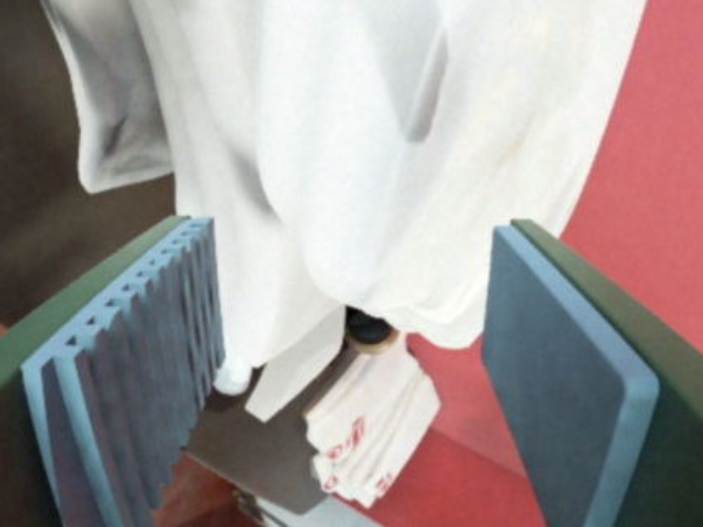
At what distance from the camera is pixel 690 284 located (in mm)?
593

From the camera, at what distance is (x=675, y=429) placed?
0.03 metres

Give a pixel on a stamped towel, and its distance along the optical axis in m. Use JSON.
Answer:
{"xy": [351, 424], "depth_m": 1.103}

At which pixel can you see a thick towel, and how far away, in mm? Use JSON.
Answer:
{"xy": [346, 463], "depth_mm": 1215}

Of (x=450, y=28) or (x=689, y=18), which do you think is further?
(x=689, y=18)

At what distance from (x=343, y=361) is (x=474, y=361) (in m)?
0.30

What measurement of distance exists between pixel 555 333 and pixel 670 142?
536mm

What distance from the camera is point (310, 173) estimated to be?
0.13 meters

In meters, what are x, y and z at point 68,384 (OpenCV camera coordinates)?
(-0.023, 0.010, 0.038)

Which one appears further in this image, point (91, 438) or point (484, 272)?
point (484, 272)

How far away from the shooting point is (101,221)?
41.0cm

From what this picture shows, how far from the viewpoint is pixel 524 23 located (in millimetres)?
123

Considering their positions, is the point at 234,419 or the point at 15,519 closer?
the point at 15,519

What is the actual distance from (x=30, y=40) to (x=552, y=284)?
34.7 cm

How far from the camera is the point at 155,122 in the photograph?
266 mm

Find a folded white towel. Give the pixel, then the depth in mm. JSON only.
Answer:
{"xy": [395, 450], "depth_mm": 1282}

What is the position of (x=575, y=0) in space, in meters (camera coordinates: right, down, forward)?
(0.073, -0.086, 0.150)

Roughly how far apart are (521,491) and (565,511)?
1.82 metres

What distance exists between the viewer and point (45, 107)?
31.4 centimetres

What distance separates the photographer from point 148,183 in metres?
0.43
